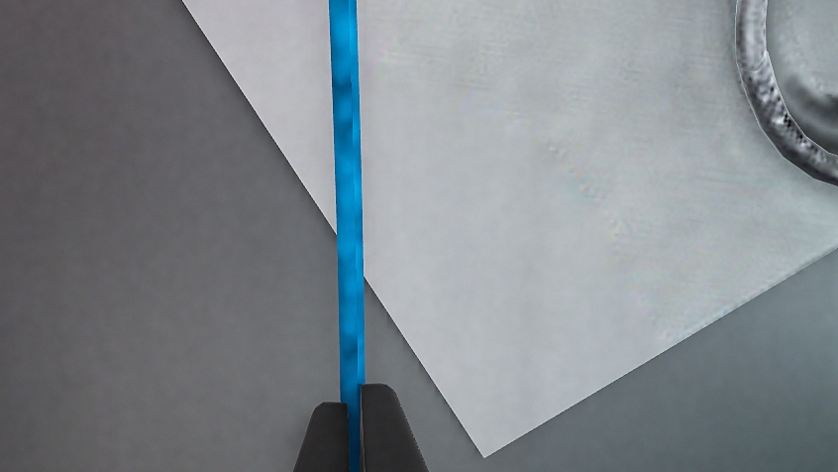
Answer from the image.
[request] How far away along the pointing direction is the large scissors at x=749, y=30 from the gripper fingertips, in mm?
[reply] I'd say 49 mm.
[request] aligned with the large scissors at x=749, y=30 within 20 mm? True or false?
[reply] false
